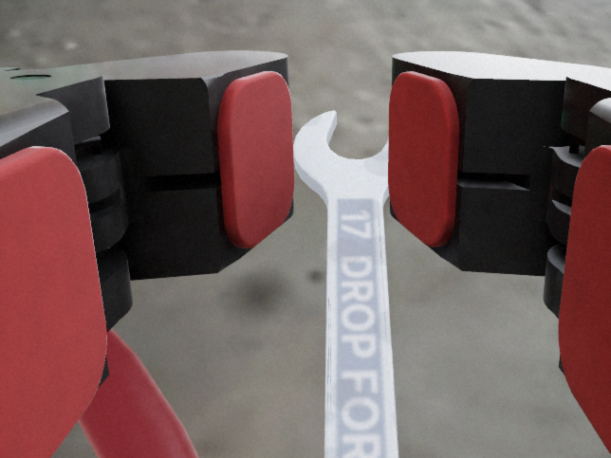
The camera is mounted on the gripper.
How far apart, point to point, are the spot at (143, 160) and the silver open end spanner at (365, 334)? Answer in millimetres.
It comes to 58 mm.

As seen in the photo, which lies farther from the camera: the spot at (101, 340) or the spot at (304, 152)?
Looks like the spot at (304, 152).

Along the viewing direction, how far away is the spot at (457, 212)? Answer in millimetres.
123 mm or so.

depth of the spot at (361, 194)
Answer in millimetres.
Close to 167 mm.

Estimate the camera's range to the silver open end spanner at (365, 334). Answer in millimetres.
Maybe 139 mm.

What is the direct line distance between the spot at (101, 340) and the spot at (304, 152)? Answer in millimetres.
About 99 mm, straight-line.

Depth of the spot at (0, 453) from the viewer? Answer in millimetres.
It's about 69 mm away.

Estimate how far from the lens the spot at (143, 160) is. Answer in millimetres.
About 120 mm.

